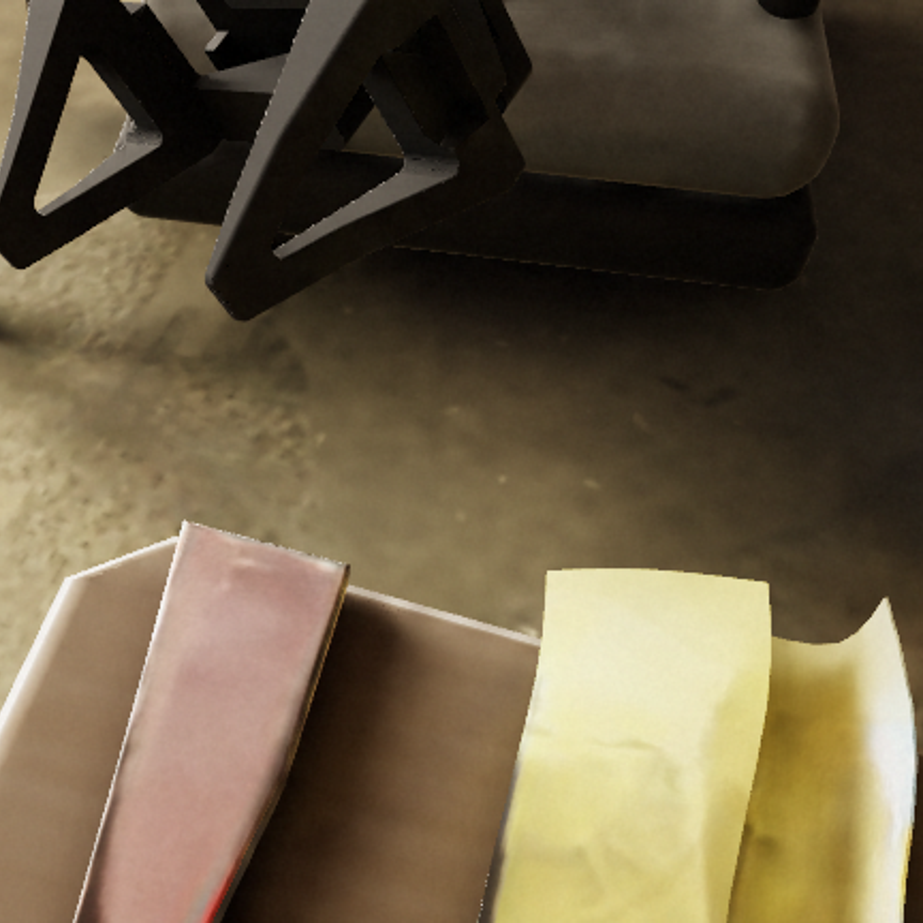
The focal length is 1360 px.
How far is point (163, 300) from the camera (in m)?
1.01
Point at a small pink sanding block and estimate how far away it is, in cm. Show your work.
Location: (182, 744)
Edge pixels: (130, 720), (290, 764)
Span in the image = sqrt((290 - 130)**2 + (764 - 720)**2) = 166 px
Physical span ~ 3.2 cm
Depth = focal length * physical span / span in the image = 1360 * 3.2 / 166 = 26.2 cm
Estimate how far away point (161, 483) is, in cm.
90.3
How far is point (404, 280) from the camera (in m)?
1.03
